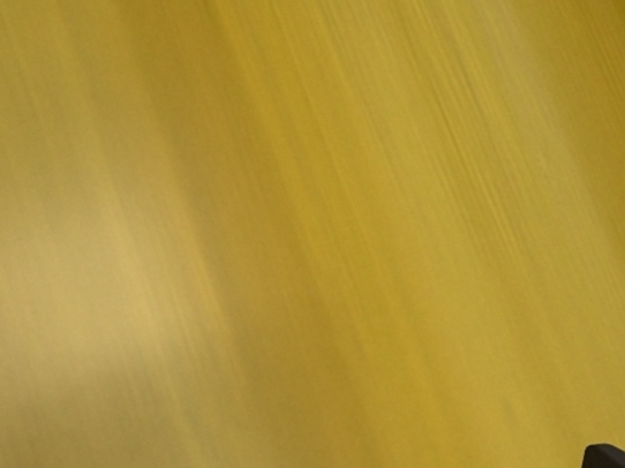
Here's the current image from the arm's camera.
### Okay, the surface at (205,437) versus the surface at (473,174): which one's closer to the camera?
Comparing the surface at (205,437) with the surface at (473,174), the nearer to the camera is the surface at (205,437).

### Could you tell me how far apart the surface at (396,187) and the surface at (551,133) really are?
Measured in 3D, the distance from the surface at (396,187) to the surface at (551,133) is 0.069 m.

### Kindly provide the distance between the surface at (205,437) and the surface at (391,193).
The direct distance between the surface at (205,437) and the surface at (391,193) works out to 0.095 m.

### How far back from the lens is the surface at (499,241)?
The distance from the camera to the surface at (499,241) comes out to 0.274 m.

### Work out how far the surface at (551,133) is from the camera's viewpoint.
From the viewpoint of this photo, the surface at (551,133) is 0.296 m away.

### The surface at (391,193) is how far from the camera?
Seen from the camera, the surface at (391,193) lies at a depth of 0.262 m.

